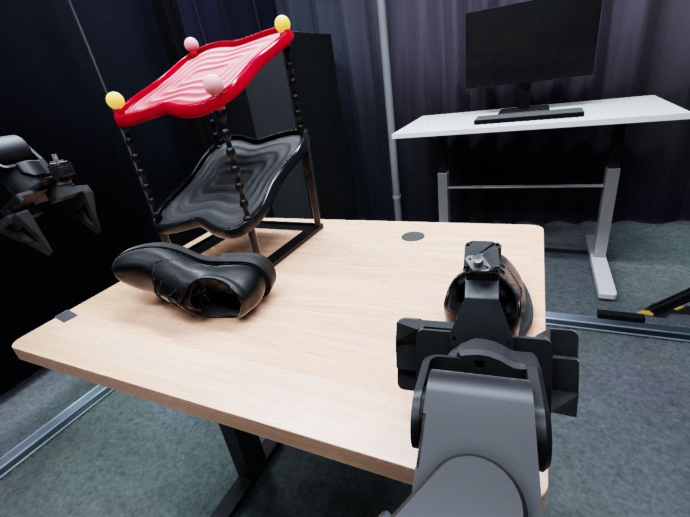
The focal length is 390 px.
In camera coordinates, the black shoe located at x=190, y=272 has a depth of sixty centimetres.
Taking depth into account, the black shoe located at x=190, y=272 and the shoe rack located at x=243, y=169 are thirty-three centimetres apart.
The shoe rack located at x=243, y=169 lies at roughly eighty-four centimetres from the camera.
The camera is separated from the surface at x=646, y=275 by one hundred seventy-eight centimetres.
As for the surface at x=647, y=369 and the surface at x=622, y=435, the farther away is the surface at x=647, y=369.
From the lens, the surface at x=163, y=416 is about one hundred thirty-nine centimetres away.
